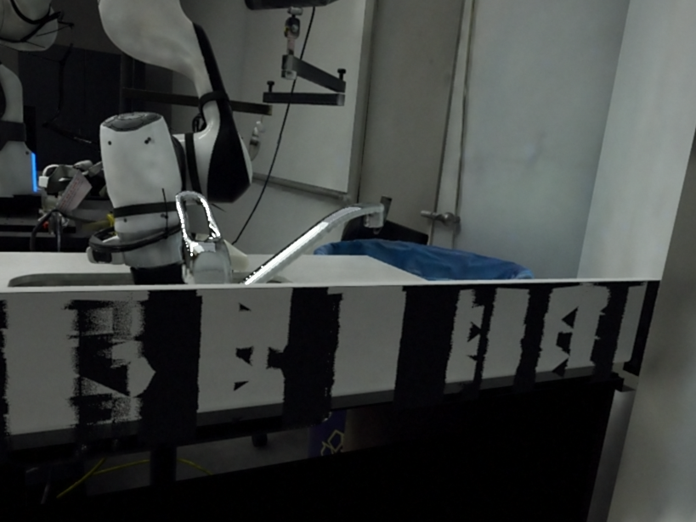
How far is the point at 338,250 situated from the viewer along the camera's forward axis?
1517mm

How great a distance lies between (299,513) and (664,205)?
1.856ft

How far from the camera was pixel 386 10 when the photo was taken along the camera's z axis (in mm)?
2228

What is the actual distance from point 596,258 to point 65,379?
1023 mm

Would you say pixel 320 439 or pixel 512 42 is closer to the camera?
pixel 320 439

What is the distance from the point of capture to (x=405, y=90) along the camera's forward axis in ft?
6.882

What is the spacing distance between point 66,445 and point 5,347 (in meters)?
0.079

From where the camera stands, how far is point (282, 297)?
41.4 centimetres

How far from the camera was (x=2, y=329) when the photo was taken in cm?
32.2

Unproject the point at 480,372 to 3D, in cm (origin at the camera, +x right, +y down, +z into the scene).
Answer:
(12.2, 10.3, 50.4)

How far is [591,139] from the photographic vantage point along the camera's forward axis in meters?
1.379

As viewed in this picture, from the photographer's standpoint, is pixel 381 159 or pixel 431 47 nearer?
pixel 431 47

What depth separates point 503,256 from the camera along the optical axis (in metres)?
1.646

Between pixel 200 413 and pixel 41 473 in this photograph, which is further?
pixel 41 473

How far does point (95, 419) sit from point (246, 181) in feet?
1.475

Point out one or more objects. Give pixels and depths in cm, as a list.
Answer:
- tap spout [291,255]: 56.4 cm

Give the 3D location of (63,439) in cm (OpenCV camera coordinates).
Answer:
(-19.4, 12.2, 36.9)

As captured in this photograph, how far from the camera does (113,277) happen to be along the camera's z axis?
802 millimetres
